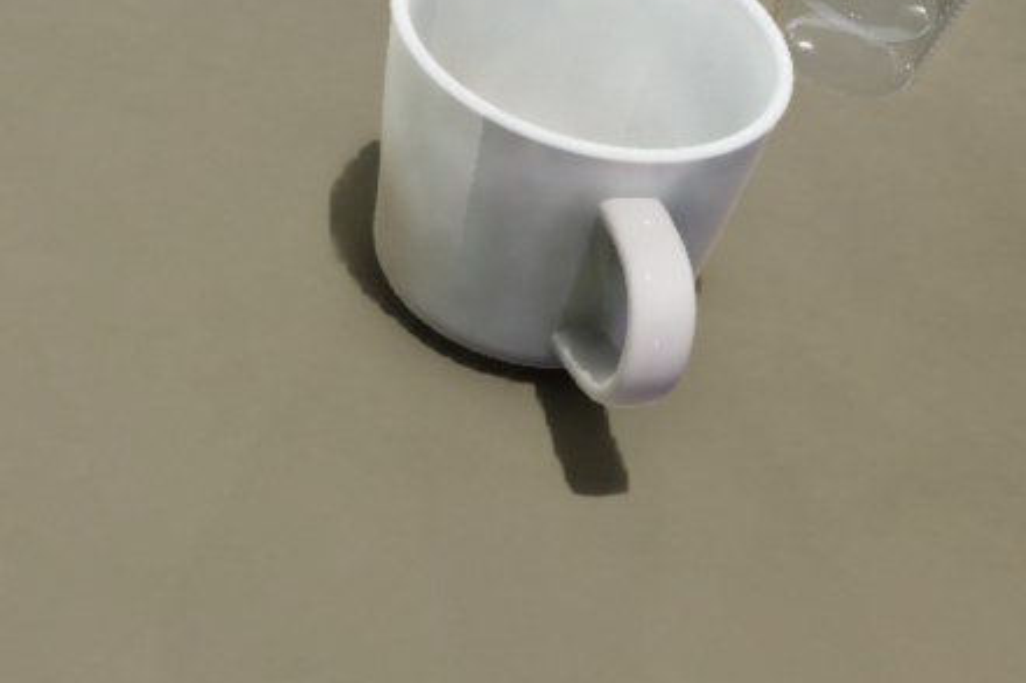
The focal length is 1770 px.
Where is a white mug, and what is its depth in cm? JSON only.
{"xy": [647, 103], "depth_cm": 43.9}
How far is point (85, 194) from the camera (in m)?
0.410
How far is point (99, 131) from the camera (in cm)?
42.7
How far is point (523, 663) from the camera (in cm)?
34.9
